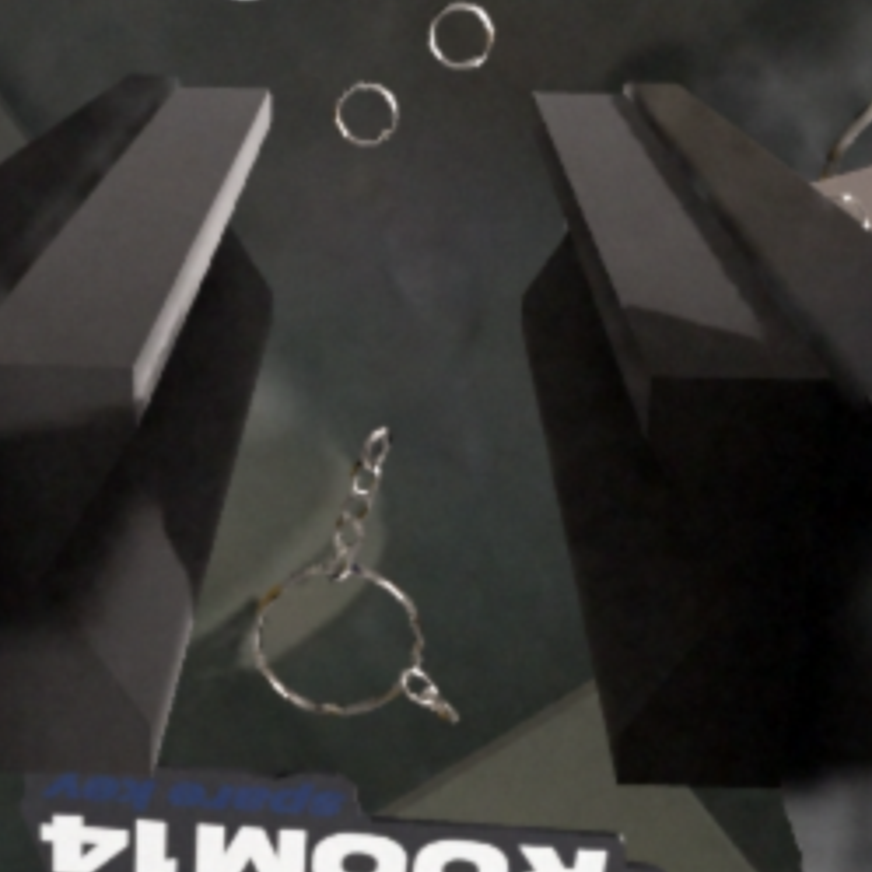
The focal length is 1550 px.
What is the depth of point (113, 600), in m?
0.074
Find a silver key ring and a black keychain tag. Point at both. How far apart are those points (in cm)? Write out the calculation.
Silver key ring: pixel (418, 642), depth ≈ 22.3 cm
Black keychain tag: pixel (323, 824), depth ≈ 23.4 cm
Difference in the image plane ≈ 3.2 cm
Depth difference = 23.4 − 22.3 = 1.1 cm
Total distance = √(difference in the image plane² + depth difference²) = √(3.2² + 1.1²) = 3.4 cm
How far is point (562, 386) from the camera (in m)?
0.108
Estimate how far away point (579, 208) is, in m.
0.091
